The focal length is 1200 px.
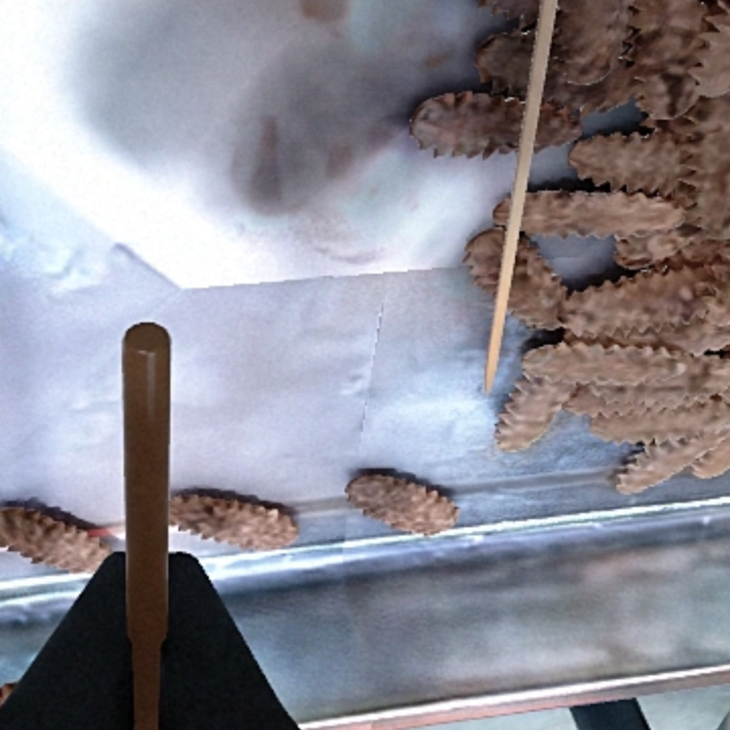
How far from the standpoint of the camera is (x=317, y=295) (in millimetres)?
313

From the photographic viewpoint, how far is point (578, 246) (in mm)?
325

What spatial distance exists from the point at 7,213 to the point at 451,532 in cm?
19.3

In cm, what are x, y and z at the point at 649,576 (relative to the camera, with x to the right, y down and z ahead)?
(9.2, 6.8, 41.8)

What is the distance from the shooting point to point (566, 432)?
1.245ft

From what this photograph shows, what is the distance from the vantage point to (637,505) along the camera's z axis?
0.418m

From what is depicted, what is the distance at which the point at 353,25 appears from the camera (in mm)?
260

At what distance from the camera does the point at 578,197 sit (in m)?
0.301

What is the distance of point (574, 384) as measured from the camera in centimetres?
35.9

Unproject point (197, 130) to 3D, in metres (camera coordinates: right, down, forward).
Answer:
(-0.038, -0.053, 0.268)

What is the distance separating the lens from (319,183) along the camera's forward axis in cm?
28.8

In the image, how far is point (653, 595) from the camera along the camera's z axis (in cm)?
41.5

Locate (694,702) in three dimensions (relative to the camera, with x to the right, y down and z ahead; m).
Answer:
(0.324, 0.332, 1.303)
